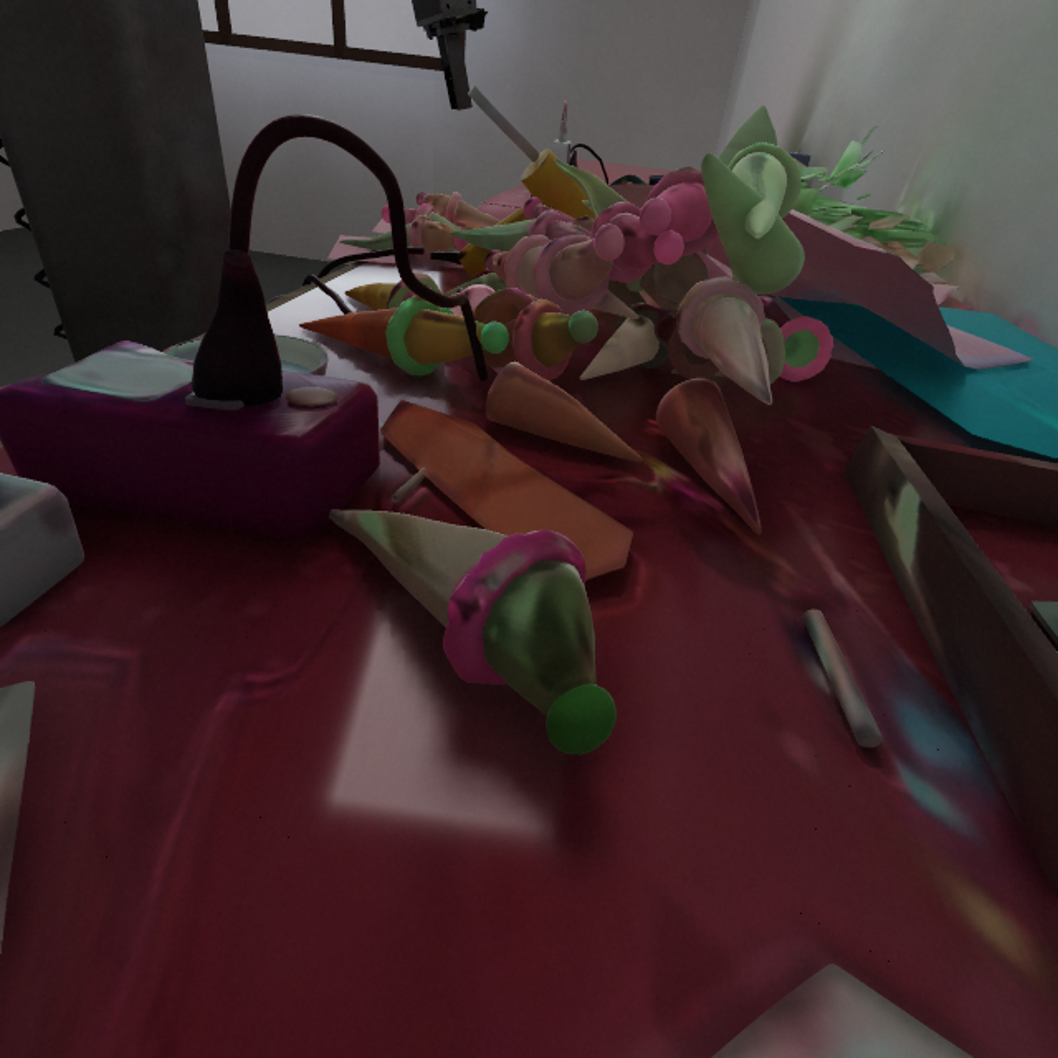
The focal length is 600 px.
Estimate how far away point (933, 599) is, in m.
0.18
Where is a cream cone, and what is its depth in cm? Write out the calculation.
Location: (536, 615)
Endpoints: (443, 646), (571, 540)
Span in pixels = √((571 - 443)² + (646 - 540)²) = 166 px
True span ≈ 3.8 cm
Distance = focal length × true span / span in pixels = 600 × 3.8 / 166 = 13.7 cm
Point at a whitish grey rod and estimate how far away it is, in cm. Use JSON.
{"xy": [853, 696], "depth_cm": 14.7}
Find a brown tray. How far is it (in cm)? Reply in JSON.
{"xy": [1024, 681], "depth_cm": 13.7}
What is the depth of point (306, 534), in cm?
18.5
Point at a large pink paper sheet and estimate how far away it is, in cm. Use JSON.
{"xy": [855, 268], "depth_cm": 33.7}
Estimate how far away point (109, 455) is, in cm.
17.6
